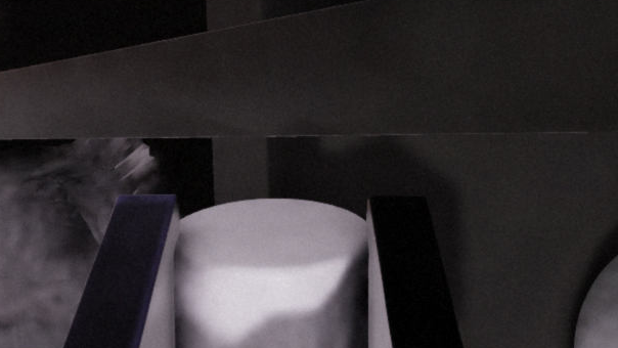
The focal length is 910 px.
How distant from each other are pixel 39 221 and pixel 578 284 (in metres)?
0.20

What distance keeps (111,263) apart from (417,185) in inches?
3.75

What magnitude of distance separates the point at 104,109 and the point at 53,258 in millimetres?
125

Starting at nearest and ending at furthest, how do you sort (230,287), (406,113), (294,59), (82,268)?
(230,287), (406,113), (294,59), (82,268)

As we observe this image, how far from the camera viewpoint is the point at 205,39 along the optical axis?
0.571 feet

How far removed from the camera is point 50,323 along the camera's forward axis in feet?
1.03

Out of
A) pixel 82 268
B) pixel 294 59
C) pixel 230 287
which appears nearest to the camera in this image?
pixel 230 287

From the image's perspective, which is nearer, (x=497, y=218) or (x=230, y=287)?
(x=230, y=287)

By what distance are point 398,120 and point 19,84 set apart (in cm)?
15.9

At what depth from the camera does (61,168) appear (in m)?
0.34

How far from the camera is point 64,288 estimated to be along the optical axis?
316 mm

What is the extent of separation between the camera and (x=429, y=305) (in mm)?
92

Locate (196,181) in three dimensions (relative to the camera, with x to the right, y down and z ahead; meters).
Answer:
(-0.052, 0.004, 0.425)

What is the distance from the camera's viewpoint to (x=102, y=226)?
1.051 feet

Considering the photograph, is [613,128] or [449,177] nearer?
[613,128]

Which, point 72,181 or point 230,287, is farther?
point 72,181

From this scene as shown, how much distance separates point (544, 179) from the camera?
205mm

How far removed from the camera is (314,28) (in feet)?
0.48

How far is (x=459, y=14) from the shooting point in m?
0.12

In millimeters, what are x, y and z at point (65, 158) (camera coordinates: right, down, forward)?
(-95, -6, 354)

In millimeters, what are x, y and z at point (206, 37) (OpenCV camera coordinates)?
(-20, -26, 174)

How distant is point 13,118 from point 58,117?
35mm

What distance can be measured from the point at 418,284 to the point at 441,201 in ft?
0.30
